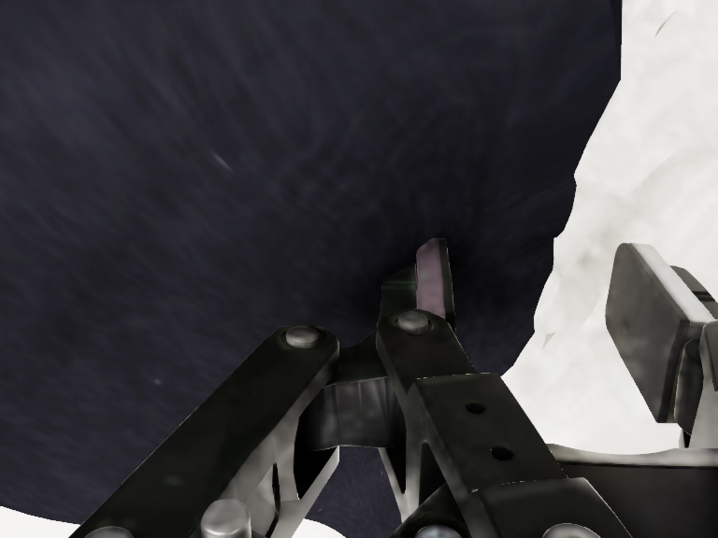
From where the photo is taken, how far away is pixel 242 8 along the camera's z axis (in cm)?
11.8

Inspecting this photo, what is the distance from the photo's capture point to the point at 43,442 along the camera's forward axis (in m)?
0.175

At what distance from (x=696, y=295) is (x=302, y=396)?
8.4 cm

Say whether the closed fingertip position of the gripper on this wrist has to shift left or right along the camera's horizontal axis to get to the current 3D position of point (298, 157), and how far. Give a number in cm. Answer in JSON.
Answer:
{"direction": "left", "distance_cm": 4.8}

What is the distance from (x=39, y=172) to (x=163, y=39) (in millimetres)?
32

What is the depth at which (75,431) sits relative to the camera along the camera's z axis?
0.175 m

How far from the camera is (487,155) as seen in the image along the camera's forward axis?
0.472ft

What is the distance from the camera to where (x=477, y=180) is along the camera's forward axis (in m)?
0.151

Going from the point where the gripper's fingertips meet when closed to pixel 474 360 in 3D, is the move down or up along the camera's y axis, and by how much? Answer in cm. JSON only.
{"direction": "down", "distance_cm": 2.2}

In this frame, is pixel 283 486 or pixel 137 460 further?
pixel 137 460

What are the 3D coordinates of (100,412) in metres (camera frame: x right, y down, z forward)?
(-0.060, 0.033, 0.172)

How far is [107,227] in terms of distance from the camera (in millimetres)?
136

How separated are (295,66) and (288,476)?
0.064 meters

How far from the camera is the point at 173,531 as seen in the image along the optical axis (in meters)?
0.082

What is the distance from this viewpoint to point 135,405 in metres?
0.174

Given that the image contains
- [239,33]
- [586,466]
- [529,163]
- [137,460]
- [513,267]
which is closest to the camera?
[586,466]

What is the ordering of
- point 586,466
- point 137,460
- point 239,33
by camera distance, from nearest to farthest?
point 586,466
point 239,33
point 137,460

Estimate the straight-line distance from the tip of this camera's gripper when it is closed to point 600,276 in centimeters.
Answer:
5.4

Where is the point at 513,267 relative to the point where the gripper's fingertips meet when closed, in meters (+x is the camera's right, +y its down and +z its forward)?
(-0.002, -0.002, 0.002)

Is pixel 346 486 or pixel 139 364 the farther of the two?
pixel 346 486

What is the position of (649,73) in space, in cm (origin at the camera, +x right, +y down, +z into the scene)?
(6.2, -4.2, 15.9)

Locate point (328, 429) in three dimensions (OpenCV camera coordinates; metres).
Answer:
(-0.005, 0.026, 0.119)

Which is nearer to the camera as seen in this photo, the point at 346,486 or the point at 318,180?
the point at 318,180

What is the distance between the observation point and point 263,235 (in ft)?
0.428

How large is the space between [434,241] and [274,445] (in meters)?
0.070
